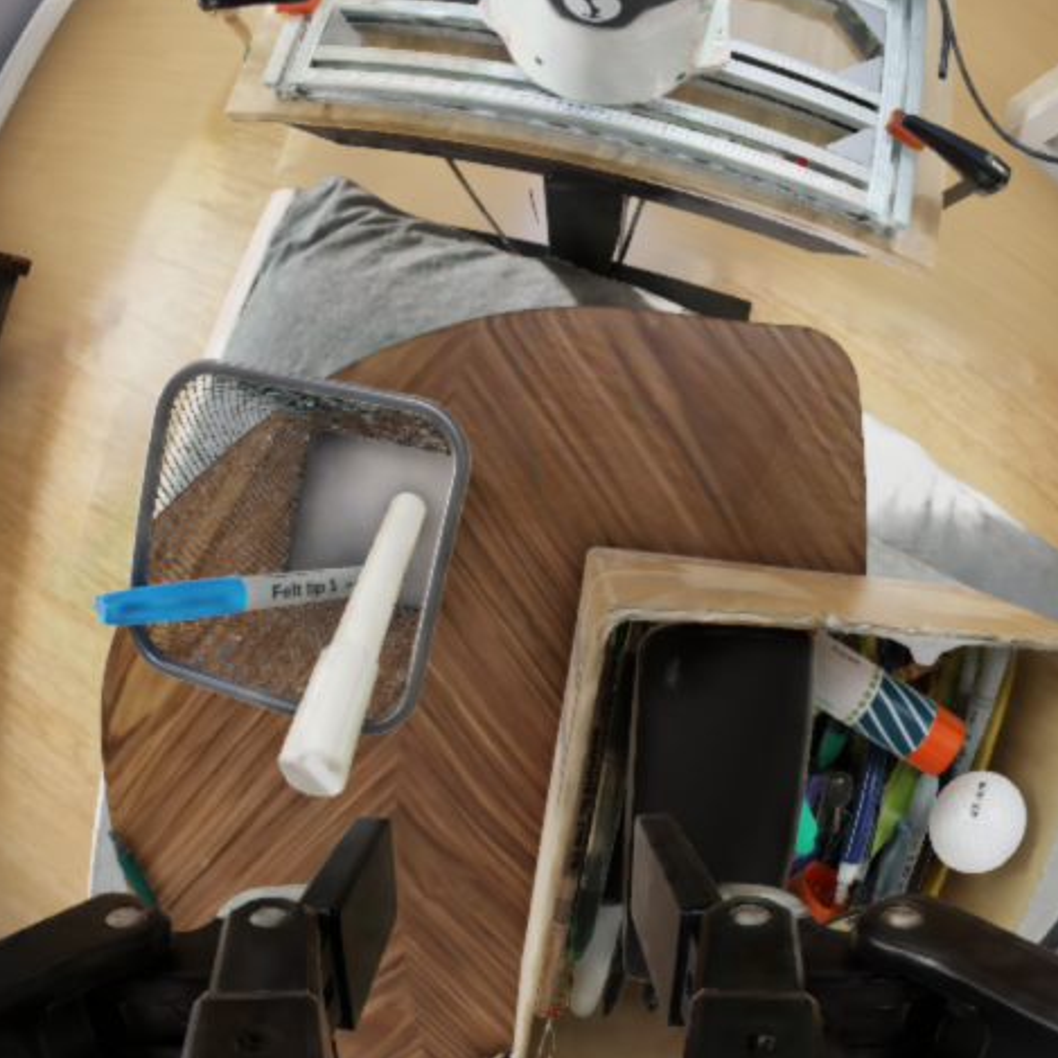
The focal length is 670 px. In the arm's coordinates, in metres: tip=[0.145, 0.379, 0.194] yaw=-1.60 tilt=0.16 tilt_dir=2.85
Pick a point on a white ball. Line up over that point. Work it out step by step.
White ball: pixel (984, 835)
Where the gripper would land: (535, 633)
Gap right in the image ≈ 0.173 m
Gap up in the image ≈ -0.059 m
Image right, in the arm's axes = (cos(yaw), sin(yaw)) = (cos(-1.60), sin(-1.60)) = (-0.029, -1.000)
Image up, in the arm's axes = (-sin(yaw), cos(yaw)) = (1.000, -0.029)
Move = gap right · image right + gap up · image up = 0.173 · (-0.029, -1.000) + (-0.059) · (1.000, -0.029) = (-0.064, -0.171) m
New position = tip + move = (0.145, 0.379) + (-0.064, -0.171) = (0.081, 0.208) m
Distance to move = √((-0.064)² + (-0.171)²) = 0.183 m
Lined up to begin with (within 0.02 m)? 0.183 ≥ 0.02, so no
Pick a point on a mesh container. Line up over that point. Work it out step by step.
Mesh container: pixel (332, 465)
Where the gripper would land: (535, 633)
Gap right in the image ≈ -0.088 m
Gap up in the image ≈ 0.074 m
Image right, in the arm's axes = (cos(yaw), sin(yaw)) = (cos(-1.60), sin(-1.60)) = (-0.029, -1.000)
Image up, in the arm's axes = (-sin(yaw), cos(yaw)) = (1.000, -0.029)
Move = gap right · image right + gap up · image up = -0.088 · (-0.029, -1.000) + 0.074 · (1.000, -0.029) = (0.077, 0.086) m
New position = tip + move = (0.145, 0.379) + (0.077, 0.086) = (0.222, 0.465) m
Distance to move = √(0.077² + 0.086²) = 0.115 m
Lined up to begin with (within 0.02 m)? 0.115 ≥ 0.02, so no
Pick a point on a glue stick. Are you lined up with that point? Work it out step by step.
Glue stick: pixel (923, 745)
Where the gripper would land: (535, 633)
Gap right in the image ≈ 0.148 m
Gap up in the image ≈ -0.027 m
Image right, in the arm's axes = (cos(yaw), sin(yaw)) = (cos(-1.60), sin(-1.60)) = (-0.029, -1.000)
Image up, in the arm's axes = (-sin(yaw), cos(yaw)) = (1.000, -0.029)
Move = gap right · image right + gap up · image up = 0.148 · (-0.029, -1.000) + (-0.027) · (1.000, -0.029) = (-0.031, -0.147) m
New position = tip + move = (0.145, 0.379) + (-0.031, -0.147) = (0.114, 0.232) m
Distance to move = √((-0.031)² + (-0.147)²) = 0.150 m
Lined up (within 0.02 m)? 0.150 ≥ 0.02, so no
